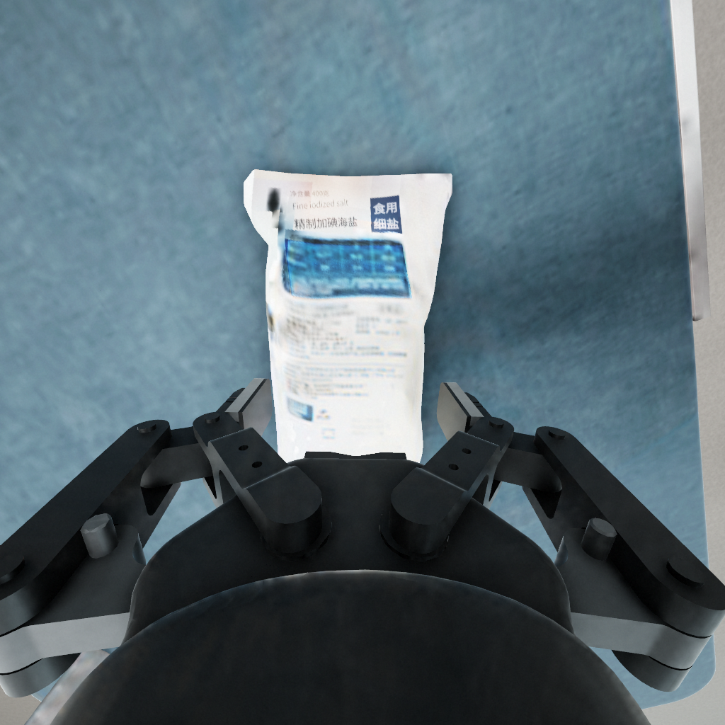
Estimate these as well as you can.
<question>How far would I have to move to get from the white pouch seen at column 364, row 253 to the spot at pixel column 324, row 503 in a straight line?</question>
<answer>121 mm.</answer>
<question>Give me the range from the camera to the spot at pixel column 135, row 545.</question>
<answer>67 mm.</answer>
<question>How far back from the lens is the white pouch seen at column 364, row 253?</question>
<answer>152 mm.</answer>
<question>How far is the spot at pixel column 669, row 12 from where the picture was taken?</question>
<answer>151 mm.</answer>
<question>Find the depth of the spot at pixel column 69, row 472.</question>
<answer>237 mm.</answer>
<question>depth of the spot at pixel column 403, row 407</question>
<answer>167 mm.</answer>
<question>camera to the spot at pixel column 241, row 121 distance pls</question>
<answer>163 mm.</answer>
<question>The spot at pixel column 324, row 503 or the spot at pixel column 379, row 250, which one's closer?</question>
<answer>The spot at pixel column 324, row 503.</answer>
